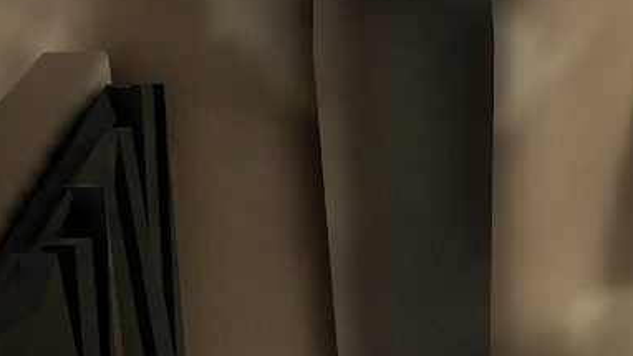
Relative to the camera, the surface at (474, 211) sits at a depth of 9 centimetres.
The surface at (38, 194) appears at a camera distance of 7 centimetres.
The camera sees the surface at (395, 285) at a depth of 10 centimetres.
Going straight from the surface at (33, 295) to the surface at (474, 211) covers 4 centimetres.
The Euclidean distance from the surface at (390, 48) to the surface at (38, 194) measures 3 centimetres.
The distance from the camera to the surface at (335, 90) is 9 centimetres.
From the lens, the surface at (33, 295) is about 6 centimetres away.
